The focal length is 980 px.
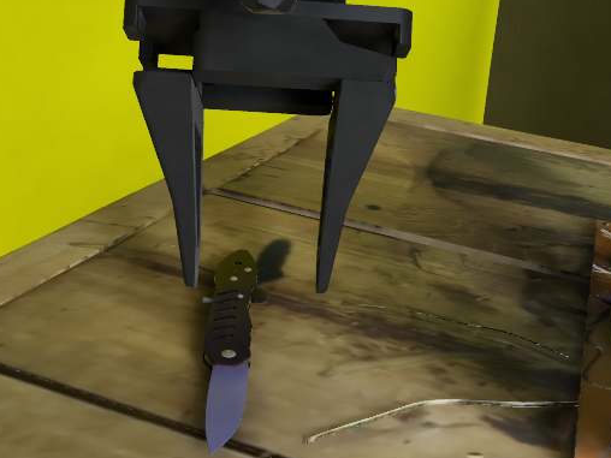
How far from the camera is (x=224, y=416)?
310 millimetres

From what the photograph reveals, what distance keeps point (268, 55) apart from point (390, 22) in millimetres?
45

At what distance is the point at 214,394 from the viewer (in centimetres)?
32.1

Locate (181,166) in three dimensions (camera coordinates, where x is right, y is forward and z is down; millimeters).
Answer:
(-44, 346, -22)

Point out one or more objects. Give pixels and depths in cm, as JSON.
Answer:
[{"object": "dark folding knife", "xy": [231, 335], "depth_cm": 35.6}]

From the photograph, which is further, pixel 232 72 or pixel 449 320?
pixel 449 320

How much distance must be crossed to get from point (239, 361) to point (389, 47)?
5.23 inches

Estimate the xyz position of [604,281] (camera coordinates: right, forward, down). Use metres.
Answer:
(0.133, 0.429, 0.024)

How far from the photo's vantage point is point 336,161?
346 millimetres

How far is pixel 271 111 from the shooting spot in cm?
40.2

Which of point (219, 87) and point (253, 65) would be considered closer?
point (253, 65)

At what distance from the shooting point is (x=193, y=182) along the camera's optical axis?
0.347 meters

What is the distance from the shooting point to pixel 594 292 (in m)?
0.418

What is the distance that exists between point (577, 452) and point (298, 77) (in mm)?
156

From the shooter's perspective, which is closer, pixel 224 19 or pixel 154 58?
pixel 224 19

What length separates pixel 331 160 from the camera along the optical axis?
34.6 centimetres

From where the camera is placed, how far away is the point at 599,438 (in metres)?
0.317

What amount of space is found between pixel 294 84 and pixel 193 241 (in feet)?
0.220
